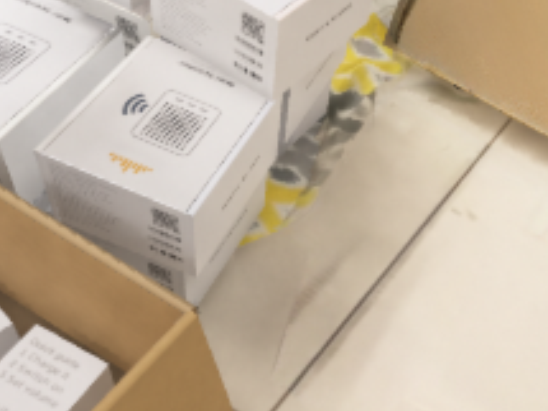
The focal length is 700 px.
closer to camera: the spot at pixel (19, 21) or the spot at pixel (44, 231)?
spot at pixel (44, 231)
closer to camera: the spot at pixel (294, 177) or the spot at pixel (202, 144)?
spot at pixel (202, 144)
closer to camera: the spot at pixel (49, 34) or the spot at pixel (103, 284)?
spot at pixel (103, 284)
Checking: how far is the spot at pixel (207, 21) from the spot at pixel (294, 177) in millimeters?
236
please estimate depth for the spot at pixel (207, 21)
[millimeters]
620
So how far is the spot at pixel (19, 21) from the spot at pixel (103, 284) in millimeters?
263
